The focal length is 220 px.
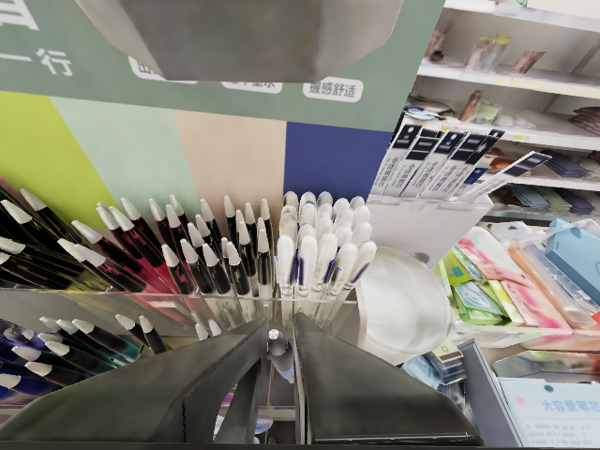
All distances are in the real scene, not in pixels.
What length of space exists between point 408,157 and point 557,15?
1.47 metres

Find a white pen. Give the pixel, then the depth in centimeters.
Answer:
(307, 262), 13.6 centimeters

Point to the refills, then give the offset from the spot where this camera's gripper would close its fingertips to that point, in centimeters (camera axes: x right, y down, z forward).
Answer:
(457,152), offset (20.1, -13.4, 17.7)

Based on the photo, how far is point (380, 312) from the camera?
0.38 meters

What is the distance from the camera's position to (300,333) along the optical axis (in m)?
0.06

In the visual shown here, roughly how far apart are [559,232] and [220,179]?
0.87m

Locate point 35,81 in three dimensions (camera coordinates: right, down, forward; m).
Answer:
(-0.138, -0.075, 0.116)

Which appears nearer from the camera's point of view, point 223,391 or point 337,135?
point 223,391

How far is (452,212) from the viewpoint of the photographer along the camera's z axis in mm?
358

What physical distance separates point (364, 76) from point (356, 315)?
0.16 metres

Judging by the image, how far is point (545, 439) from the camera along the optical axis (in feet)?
0.93

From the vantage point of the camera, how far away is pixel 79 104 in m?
0.12

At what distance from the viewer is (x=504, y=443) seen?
0.950ft

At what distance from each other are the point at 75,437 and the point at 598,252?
3.095ft

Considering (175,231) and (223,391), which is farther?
(175,231)

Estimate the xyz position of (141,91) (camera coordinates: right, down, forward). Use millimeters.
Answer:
(-85, -72, 120)

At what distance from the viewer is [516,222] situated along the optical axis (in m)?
0.68

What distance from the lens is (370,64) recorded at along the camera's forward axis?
112mm

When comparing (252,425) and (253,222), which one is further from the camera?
(253,222)

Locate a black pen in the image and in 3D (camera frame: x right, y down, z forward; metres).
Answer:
[53, 261], at (-0.175, 0.026, 0.159)
